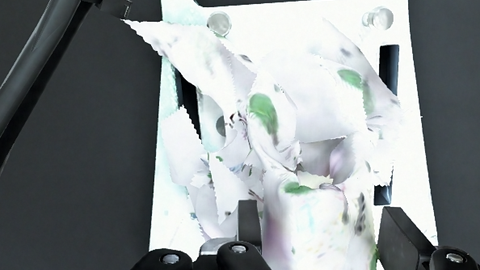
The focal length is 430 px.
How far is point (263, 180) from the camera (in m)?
0.151
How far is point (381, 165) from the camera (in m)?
0.243
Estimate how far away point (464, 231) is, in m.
0.293
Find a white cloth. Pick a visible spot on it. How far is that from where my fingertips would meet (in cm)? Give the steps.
Where the fingertips would meet: pixel (315, 222), depth ~ 17.1 cm
White cloth: pixel (304, 136), depth ~ 20.8 cm
Forward = object depth - fingertip depth = 20.8 - 17.1 = 3.7 cm
Right of the fingertips ~ 0.1 cm
Down from the fingertips ~ -3.7 cm
Total distance = sqrt(forward**2 + right**2 + down**2) = sqrt(3.7**2 + 0.1**2 + (-3.7)**2) = 5.2 cm
